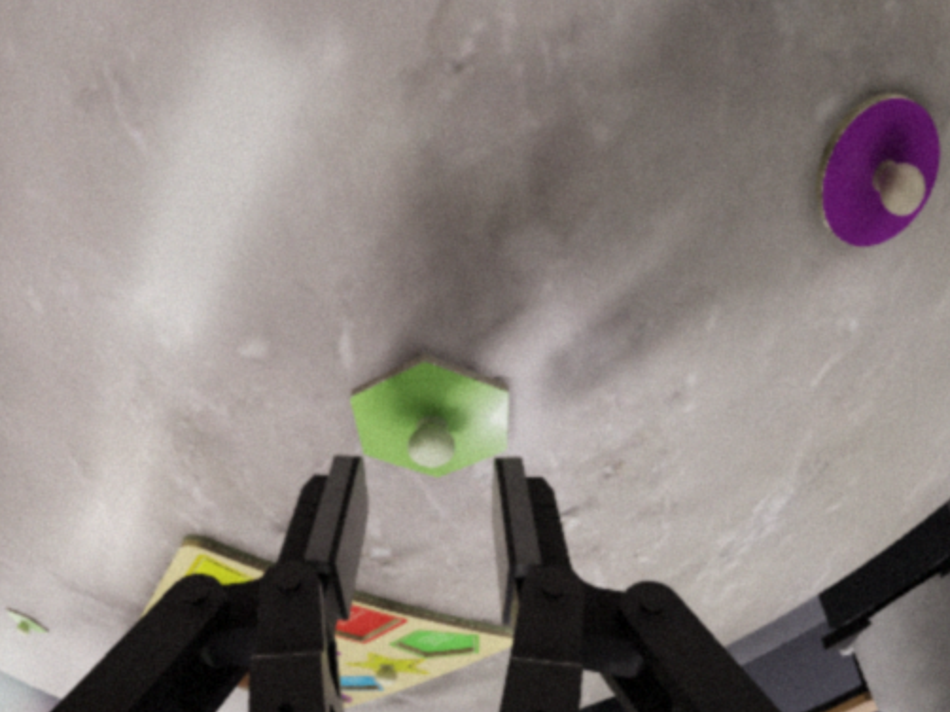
Query: For a straight-on approach to the point at column 816, row 127, what lateral and vertical repositioning does the gripper need first?
A: 92 mm to the right / 93 mm up B: 92 mm to the right / 93 mm down C: 92 mm to the left / 93 mm down D: 92 mm to the left / 93 mm up
Result: A
Query: Is the point at column 615, row 345 within 30 mm of the gripper's line of approach?
A: No B: Yes
Result: A
Query: In the photo, does the point at column 152, row 470 appear to the left of the hand?
A: Yes B: No
Result: A
Query: Report the depth value at the point at column 152, row 470.
A: 181 mm B: 269 mm
Result: A
